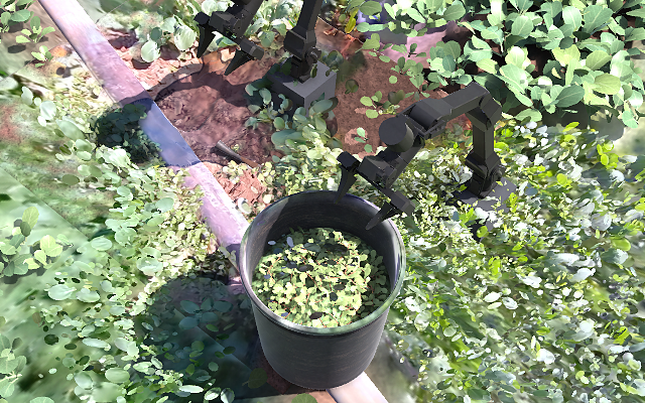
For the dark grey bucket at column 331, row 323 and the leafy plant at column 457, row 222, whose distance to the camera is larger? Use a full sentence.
In terms of distance to the camera, between the dark grey bucket at column 331, row 323 and the leafy plant at column 457, row 222 the larger belongs to the leafy plant.
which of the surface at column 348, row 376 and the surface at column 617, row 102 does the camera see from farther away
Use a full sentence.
Looking at the surface at column 348, row 376 and the surface at column 617, row 102, the one further back is the surface at column 617, row 102.
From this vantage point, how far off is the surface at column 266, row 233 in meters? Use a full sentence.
The z-distance from the camera to the surface at column 266, row 233 is 2.11 m.
